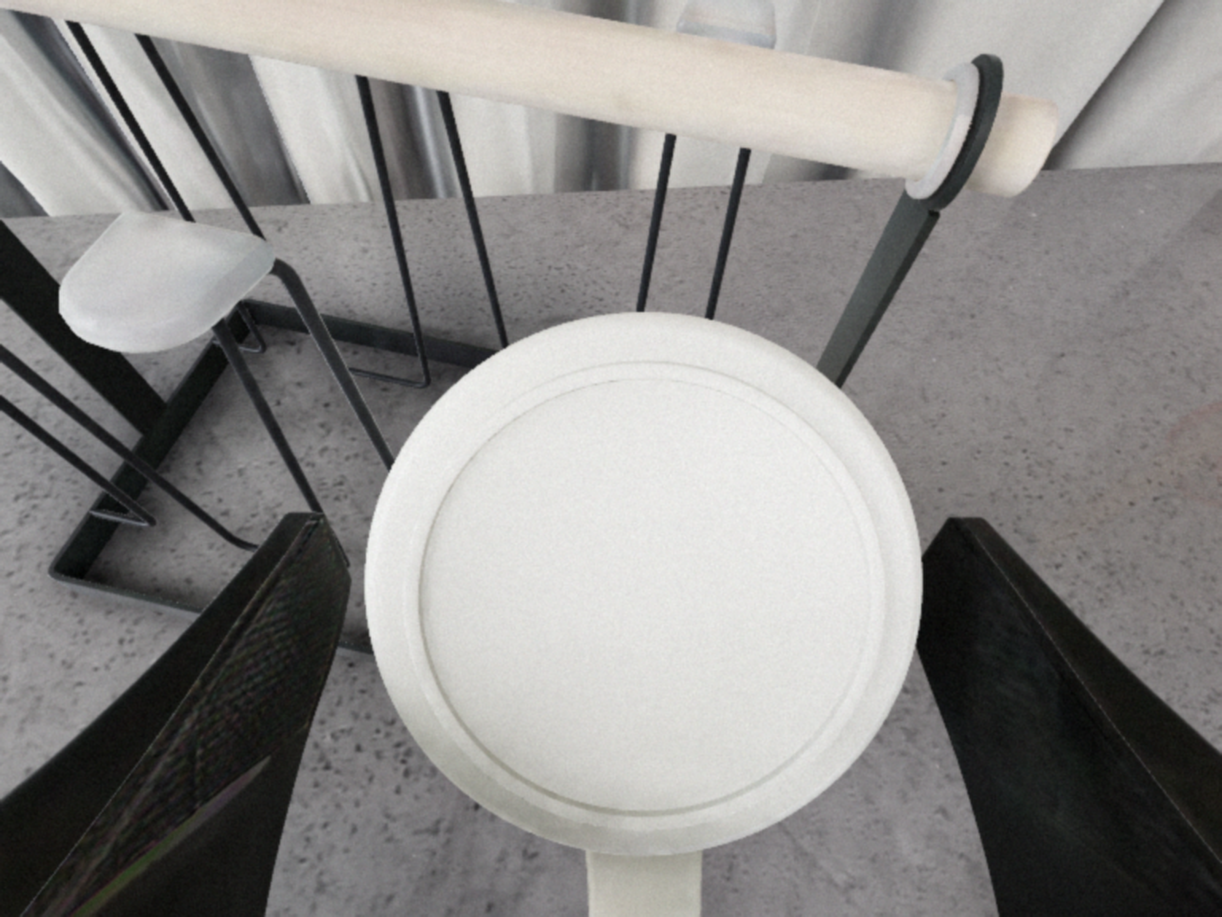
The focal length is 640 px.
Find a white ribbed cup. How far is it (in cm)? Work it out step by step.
Position in the image: (622, 663)
Edge pixels: (448, 779), (838, 389)
Size in the image = sqrt((838 - 448)**2 + (779 - 389)**2) = 552 px
True size ~ 7.3 cm
Distance = focal length * true size / size in the image = 640 * 7.3 / 552 = 8.5 cm
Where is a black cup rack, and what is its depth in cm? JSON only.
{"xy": [941, 123], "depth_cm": 9.2}
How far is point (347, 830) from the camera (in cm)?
19.2
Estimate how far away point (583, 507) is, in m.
0.08
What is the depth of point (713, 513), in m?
0.08
